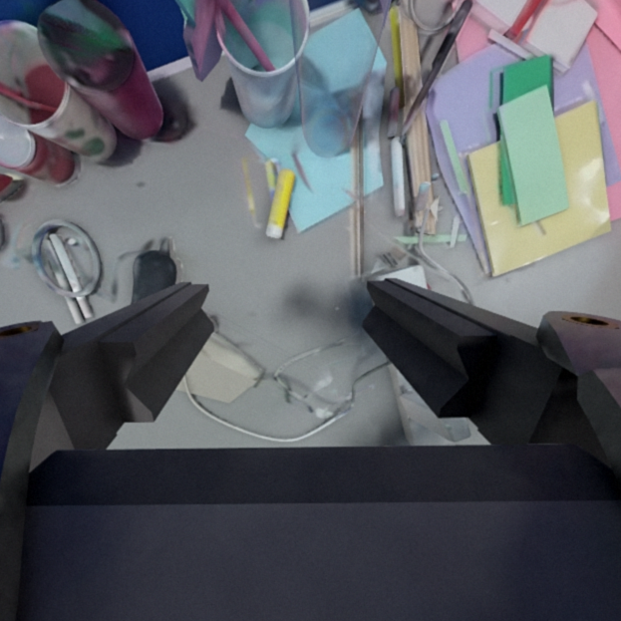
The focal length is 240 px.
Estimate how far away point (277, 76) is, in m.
0.197
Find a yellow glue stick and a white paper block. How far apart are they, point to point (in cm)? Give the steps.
Yellow glue stick: at (285, 193), depth ~ 26.6 cm
White paper block: at (560, 15), depth ~ 24.8 cm
Offset in the image plane ~ 33.4 cm
Depth offset = 26.6 - 24.8 = 1.8 cm
Distance = sqrt(offset in the image plane**2 + depth offset**2) = sqrt(33.4**2 + 1.8**2) = 33.4 cm
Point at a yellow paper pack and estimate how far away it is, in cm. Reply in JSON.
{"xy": [586, 222], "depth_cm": 28.5}
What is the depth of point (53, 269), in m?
0.288
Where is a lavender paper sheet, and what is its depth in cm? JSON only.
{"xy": [475, 95], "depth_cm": 26.5}
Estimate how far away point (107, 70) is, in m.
0.191
